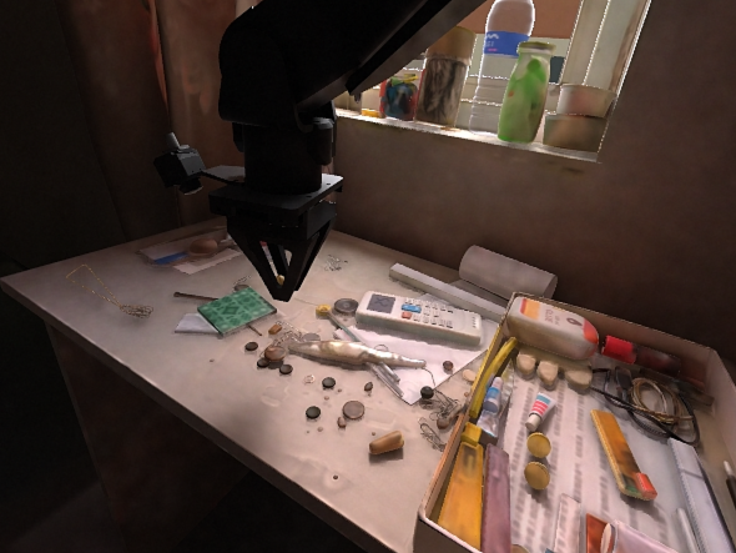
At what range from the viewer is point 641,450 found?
0.31 m

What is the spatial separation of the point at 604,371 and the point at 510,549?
23.7cm

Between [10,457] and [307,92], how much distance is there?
4.272 ft

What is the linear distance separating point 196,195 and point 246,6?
0.32m

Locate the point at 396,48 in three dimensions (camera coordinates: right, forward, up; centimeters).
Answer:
(1.5, 17.7, 11.6)

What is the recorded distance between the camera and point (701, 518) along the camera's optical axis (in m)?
0.25

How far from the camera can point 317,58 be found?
21.1 centimetres

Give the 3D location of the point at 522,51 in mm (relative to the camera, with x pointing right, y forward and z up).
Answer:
(210, 459, 305)

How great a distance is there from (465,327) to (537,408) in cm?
11.9

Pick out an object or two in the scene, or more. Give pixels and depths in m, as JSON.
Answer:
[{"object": "white glue bottle", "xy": [552, 336], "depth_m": 0.383}, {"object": "white paper", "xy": [409, 385], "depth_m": 0.355}, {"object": "white remote control", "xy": [394, 318], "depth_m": 0.421}, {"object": "flat yellow container", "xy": [459, 511], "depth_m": 0.240}, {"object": "white marker", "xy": [719, 551], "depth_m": 0.232}]

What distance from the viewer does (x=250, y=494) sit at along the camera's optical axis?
3.172ft

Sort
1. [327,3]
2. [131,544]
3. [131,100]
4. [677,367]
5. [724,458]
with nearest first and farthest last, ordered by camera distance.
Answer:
[327,3] < [724,458] < [677,367] < [131,100] < [131,544]

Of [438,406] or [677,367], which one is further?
[677,367]

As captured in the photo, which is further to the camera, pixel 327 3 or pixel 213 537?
pixel 213 537

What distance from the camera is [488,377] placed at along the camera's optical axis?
1.109ft

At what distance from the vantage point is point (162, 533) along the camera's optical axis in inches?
32.07

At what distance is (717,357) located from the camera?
0.35m

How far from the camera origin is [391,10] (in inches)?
6.17
